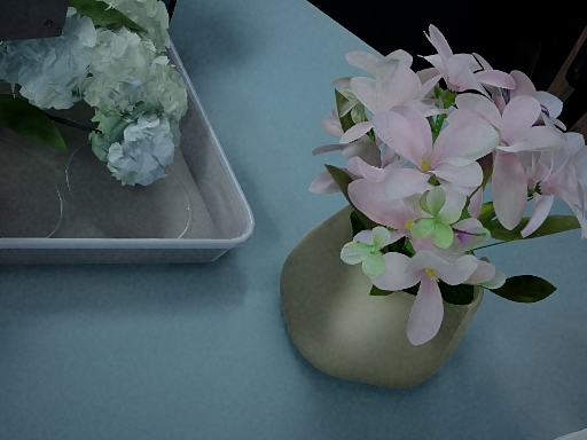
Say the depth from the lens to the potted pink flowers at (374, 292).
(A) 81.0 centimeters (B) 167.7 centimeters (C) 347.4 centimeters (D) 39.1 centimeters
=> A
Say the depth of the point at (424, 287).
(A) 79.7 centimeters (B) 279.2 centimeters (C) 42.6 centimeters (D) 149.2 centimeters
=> A
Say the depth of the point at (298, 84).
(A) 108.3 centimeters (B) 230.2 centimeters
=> A
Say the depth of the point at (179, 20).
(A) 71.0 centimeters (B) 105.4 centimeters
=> B
